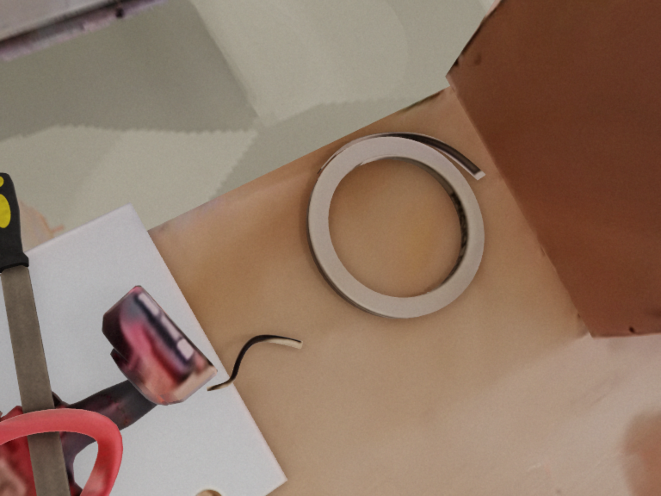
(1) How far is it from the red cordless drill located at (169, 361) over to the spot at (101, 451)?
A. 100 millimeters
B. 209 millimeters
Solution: A
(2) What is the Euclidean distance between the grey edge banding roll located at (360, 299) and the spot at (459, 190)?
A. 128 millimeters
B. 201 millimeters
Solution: B
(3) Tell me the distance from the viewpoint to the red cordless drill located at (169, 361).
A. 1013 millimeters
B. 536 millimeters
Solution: B
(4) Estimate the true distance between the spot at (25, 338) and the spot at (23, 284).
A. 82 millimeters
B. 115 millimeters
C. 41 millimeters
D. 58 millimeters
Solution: D
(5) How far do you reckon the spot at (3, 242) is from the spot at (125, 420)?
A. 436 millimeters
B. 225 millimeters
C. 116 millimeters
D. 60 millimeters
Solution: B
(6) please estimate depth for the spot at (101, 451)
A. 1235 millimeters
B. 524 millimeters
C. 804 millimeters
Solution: B
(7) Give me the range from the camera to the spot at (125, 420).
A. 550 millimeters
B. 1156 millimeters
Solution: A
